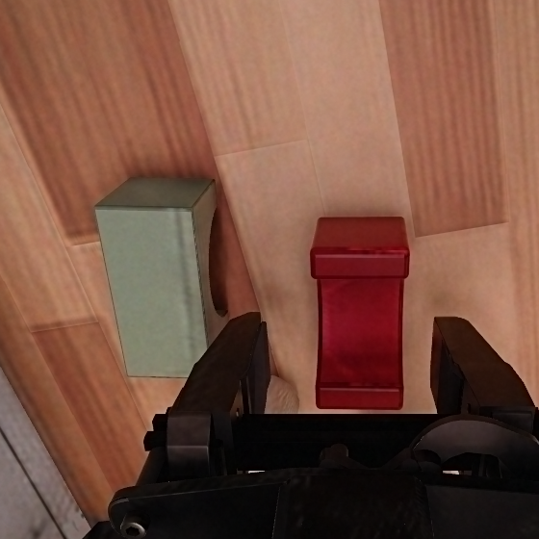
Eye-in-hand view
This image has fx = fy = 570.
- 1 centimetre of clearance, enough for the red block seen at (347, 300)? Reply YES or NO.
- NO
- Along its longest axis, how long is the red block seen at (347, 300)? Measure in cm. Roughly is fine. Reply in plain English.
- About 6 centimetres.
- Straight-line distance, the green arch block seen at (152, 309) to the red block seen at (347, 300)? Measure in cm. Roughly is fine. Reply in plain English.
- Approximately 6 centimetres.
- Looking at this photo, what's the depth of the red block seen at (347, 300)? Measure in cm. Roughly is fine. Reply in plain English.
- 19 centimetres.
